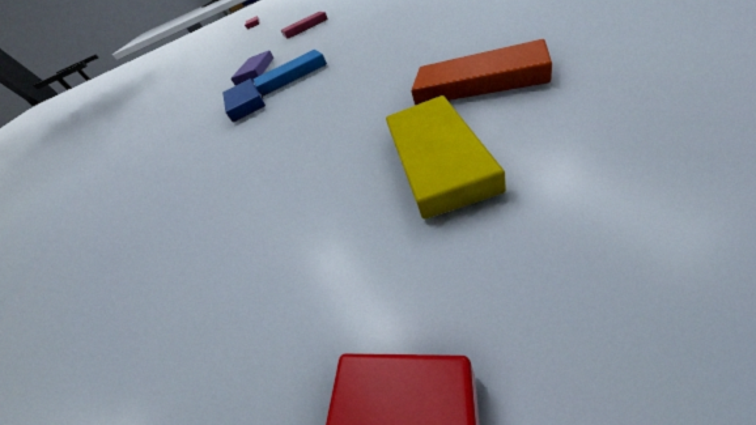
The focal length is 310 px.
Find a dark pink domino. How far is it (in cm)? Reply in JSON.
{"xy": [288, 32], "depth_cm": 28.1}
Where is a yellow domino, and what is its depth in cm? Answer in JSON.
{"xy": [458, 177], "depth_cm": 6.7}
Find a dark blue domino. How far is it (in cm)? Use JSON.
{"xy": [243, 102], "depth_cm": 16.0}
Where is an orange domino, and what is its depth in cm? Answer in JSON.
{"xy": [536, 62], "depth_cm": 9.2}
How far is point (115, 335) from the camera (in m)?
0.077
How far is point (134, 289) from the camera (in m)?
0.088
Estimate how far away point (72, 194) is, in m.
0.166
